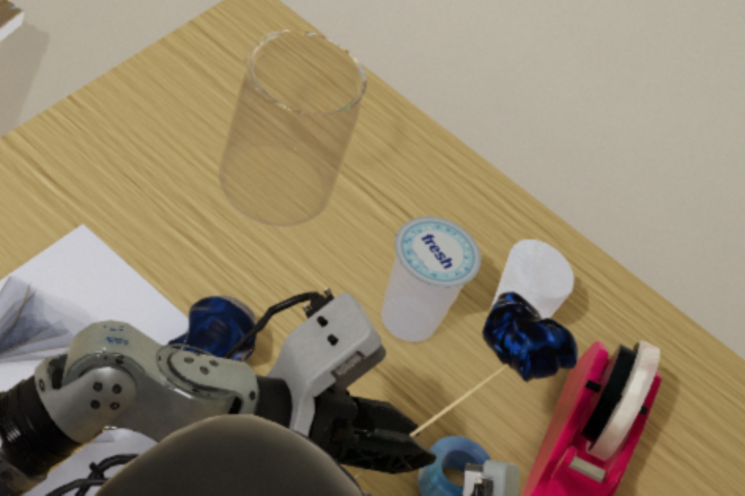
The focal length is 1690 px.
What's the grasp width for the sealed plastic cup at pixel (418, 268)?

6 cm

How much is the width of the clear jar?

10 cm

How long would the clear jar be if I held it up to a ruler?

17 cm

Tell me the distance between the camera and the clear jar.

151 cm

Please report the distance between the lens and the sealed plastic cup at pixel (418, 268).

134 cm

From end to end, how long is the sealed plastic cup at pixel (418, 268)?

11 cm

